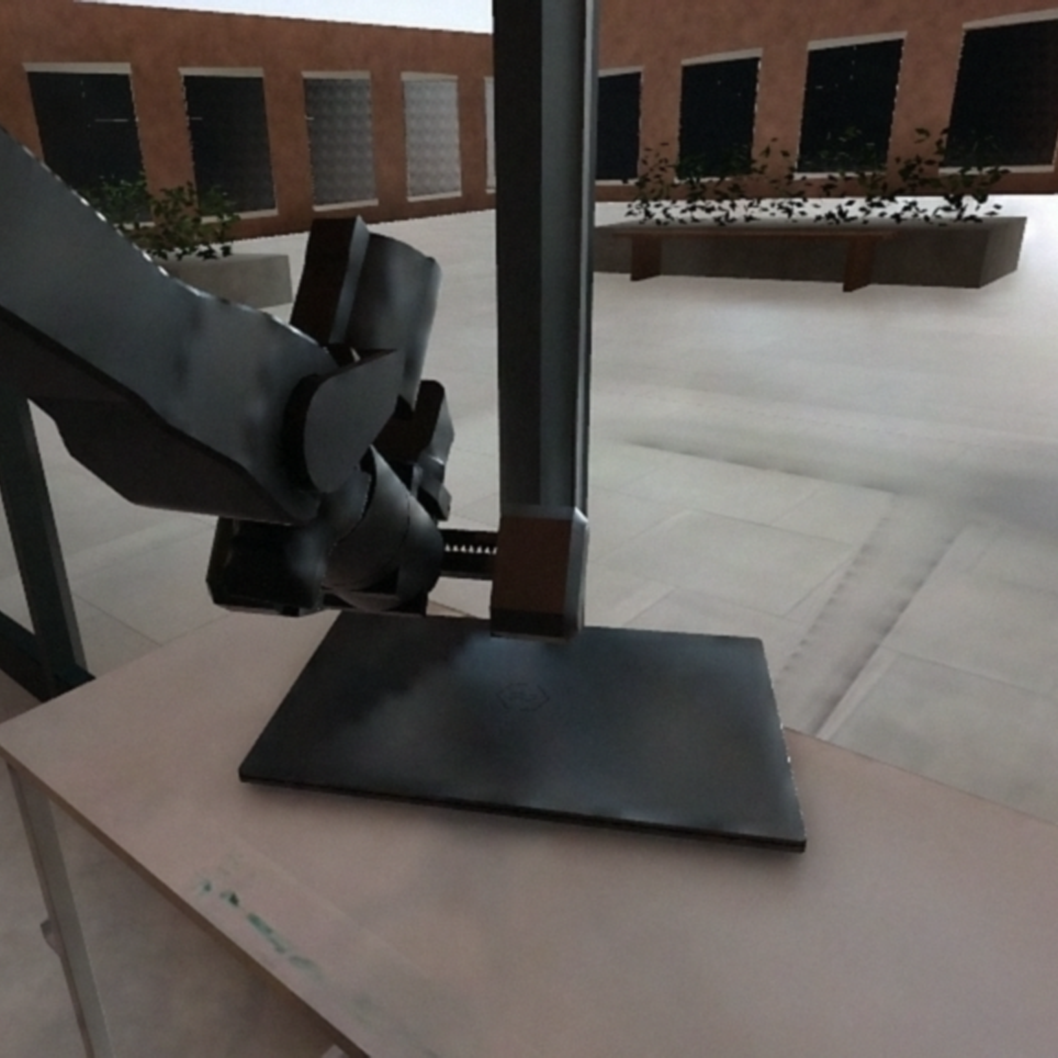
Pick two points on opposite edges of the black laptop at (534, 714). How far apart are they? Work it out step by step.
True size ≈ 37.1 cm
Edges: (294, 685), (785, 746)
Size in pixels = √((785 − 294)² + (746 − 685)²) = 495 px
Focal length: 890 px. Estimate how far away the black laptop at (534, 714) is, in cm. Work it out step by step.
Distance = focal length × true size ÷ size in pixels = 890 × 37.1 ÷ 495 = 66.7 cm
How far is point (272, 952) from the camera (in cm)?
50.9
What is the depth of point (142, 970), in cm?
139.7
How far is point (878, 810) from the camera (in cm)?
58.6
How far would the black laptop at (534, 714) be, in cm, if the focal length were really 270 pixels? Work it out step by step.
Distance = focal length × true size ÷ size in pixels = 270 × 37.1 ÷ 495 = 20.2 cm
